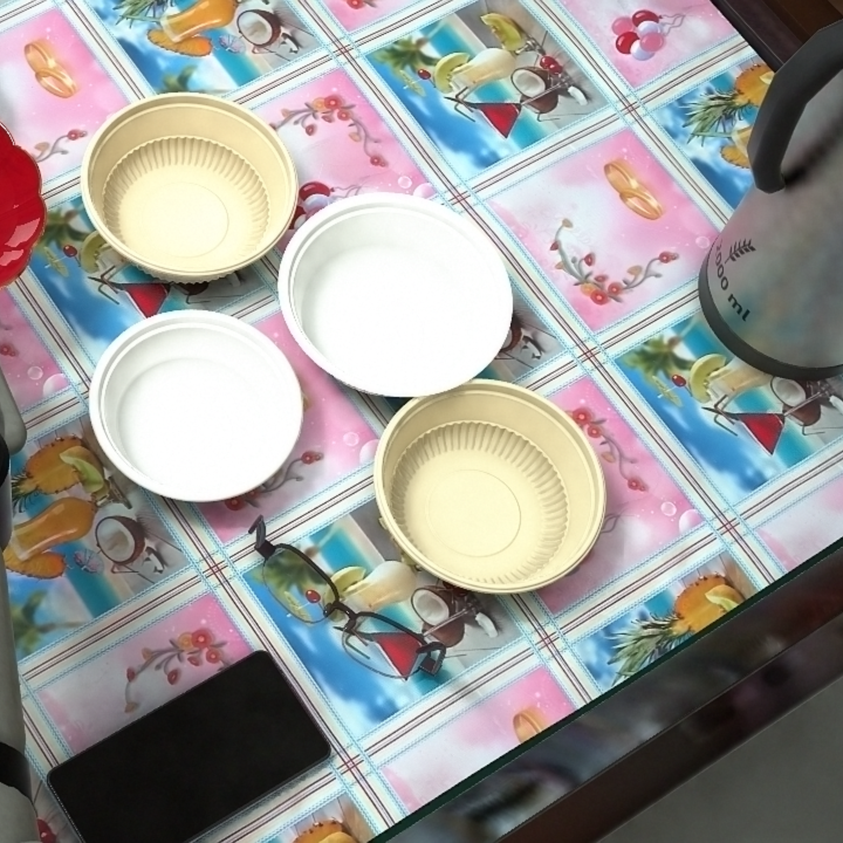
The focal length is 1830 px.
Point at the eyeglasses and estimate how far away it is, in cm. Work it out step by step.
Position in the image: (302, 574)
Endpoints: (255, 550), (433, 676)
Span in the image = sqrt((433 - 255)**2 + (676 - 550)**2) = 218 px
Actual span ~ 13.5 cm
Distance = focal length * actual span / span in the image = 1830 * 13.5 / 218 = 113.3 cm
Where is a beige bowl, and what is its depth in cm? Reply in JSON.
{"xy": [175, 156], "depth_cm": 128.4}
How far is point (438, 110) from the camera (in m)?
1.323
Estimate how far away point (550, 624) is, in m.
1.151
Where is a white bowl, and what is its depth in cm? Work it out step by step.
Position in the image: (396, 333)
Endpoints: (278, 295), (511, 295)
Span in the image = 511 - 278 = 233 px
Actual span ~ 15.3 cm
Distance = focal length * actual span / span in the image = 1830 * 15.3 / 233 = 120.2 cm
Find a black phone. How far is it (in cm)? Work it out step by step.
Position in the image: (238, 708)
Endpoints: (75, 832), (302, 701)
Span in the image = sqrt((302 - 75)**2 + (832 - 701)**2) = 262 px
Actual span ~ 15.8 cm
Distance = focal length * actual span / span in the image = 1830 * 15.8 / 262 = 110.4 cm
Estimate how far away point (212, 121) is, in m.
1.263
